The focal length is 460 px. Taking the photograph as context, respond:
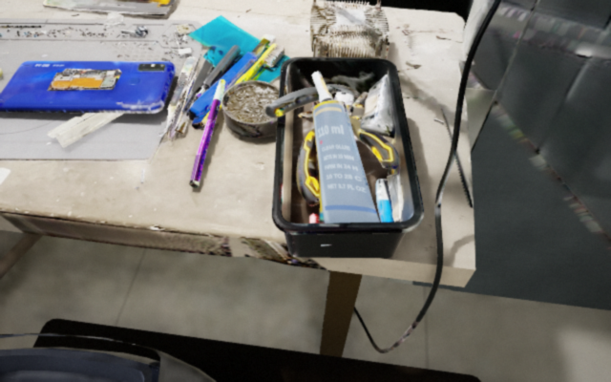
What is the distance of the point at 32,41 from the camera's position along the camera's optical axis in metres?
0.53

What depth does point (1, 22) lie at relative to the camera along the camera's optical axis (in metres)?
0.55

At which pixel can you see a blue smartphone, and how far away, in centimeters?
[140, 95], 44.7 centimeters

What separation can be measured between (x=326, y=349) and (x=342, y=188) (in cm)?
56.7

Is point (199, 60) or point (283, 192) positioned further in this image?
point (199, 60)

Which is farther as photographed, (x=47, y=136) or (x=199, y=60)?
(x=199, y=60)

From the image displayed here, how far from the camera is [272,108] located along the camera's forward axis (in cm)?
37.1

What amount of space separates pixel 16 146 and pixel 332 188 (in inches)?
11.81

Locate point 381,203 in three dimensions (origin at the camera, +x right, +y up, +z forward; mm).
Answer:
(60, -10, 367)

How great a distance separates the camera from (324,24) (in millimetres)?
498

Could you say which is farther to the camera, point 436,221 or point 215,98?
point 215,98

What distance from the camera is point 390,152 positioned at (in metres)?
0.36

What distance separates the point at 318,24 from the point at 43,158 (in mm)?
303

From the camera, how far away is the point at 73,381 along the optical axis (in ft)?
1.98

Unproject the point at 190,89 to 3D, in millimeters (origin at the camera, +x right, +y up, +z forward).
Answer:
(-118, 105, 476)

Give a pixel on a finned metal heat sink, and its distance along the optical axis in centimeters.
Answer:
(331, 21), 49.1 centimeters

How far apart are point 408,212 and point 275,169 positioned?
0.338 feet

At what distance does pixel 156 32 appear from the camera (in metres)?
0.54

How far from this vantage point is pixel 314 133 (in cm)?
38.0
